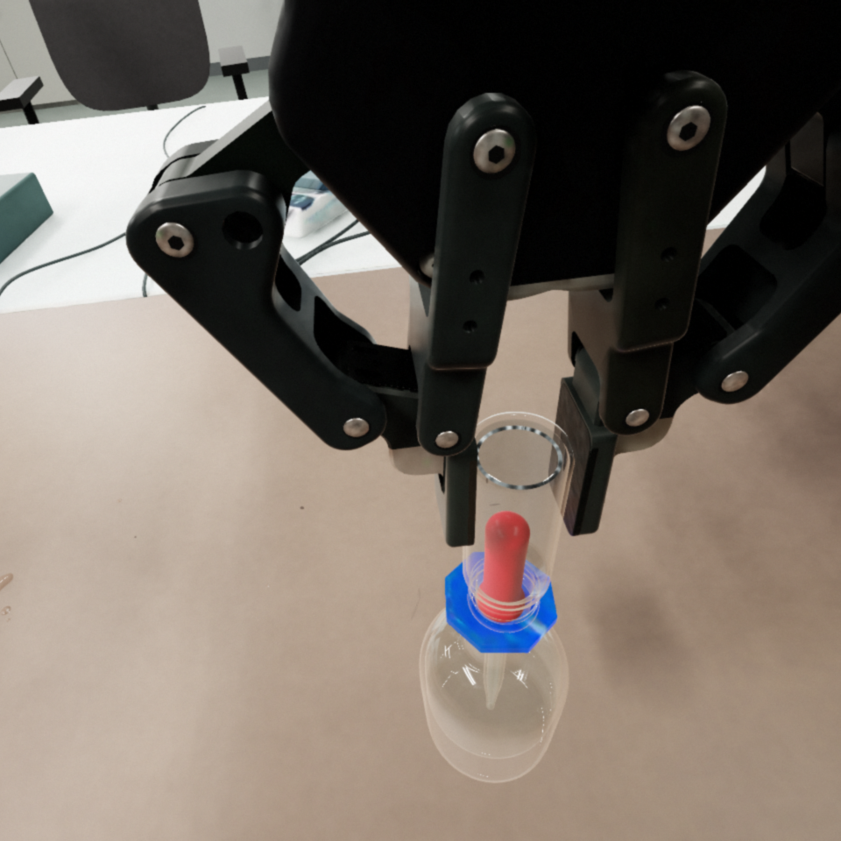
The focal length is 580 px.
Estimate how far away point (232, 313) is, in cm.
9.5
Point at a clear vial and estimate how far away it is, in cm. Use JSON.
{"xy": [521, 475], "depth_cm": 13.4}
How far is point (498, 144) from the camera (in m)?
0.07
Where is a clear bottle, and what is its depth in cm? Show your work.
Position in the image: (471, 678)
Endpoints: (419, 660), (567, 692)
Apparent size = sqrt((567 - 419)^2 + (692 - 660)^2) = 151 px
Real size ≈ 5.4 cm
Distance = focal length * real size / apparent size = 580 * 5.4 / 151 = 20.7 cm
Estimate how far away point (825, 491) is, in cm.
33.6
